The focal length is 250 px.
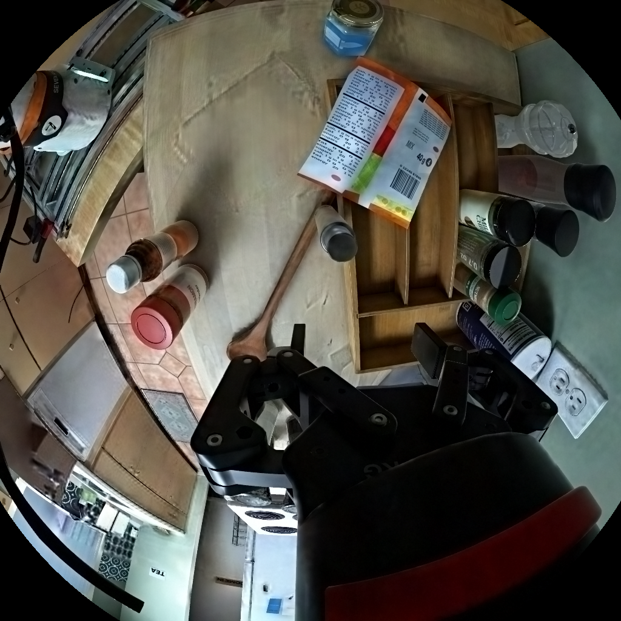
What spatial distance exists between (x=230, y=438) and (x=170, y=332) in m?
0.20

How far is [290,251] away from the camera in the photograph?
12.16 inches

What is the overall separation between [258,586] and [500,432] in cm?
195.2

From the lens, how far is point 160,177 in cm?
25.0

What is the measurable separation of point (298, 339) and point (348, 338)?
0.25 meters

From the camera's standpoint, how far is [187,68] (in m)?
0.18

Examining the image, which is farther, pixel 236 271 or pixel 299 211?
pixel 236 271

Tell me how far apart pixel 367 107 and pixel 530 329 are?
0.974 feet

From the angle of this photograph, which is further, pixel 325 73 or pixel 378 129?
pixel 325 73

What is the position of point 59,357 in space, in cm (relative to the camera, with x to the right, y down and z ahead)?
(-148.6, 27.8, 93.7)

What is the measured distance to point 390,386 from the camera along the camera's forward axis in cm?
9.6

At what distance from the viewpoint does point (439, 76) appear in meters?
0.19

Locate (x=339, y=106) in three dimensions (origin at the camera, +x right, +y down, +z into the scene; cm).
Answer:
(2.4, -17.3, 16.3)

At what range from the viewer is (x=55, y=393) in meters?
0.85

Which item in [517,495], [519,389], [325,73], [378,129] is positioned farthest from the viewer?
[325,73]

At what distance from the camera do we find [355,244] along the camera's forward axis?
0.15 m

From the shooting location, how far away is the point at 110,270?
0.16m
